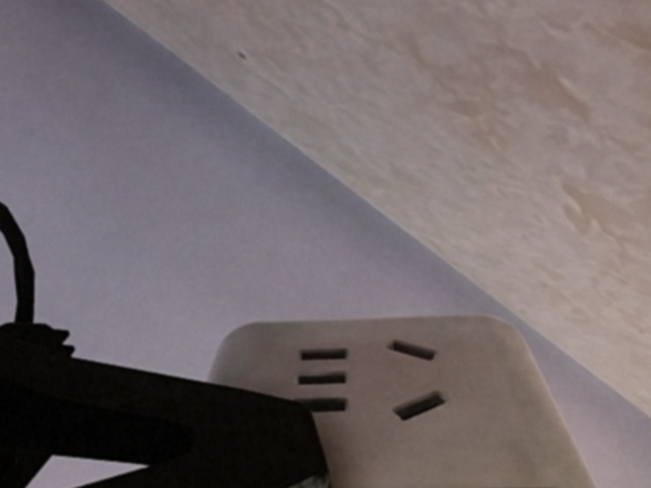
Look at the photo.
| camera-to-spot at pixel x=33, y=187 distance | 513 mm |
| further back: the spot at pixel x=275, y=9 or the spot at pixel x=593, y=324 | The spot at pixel x=593, y=324 |
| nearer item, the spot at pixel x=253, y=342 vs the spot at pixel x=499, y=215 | The spot at pixel x=253, y=342 |
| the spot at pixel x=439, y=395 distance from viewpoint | 86 mm |
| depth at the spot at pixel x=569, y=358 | 617 mm |
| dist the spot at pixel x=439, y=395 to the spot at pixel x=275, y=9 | 315 mm |
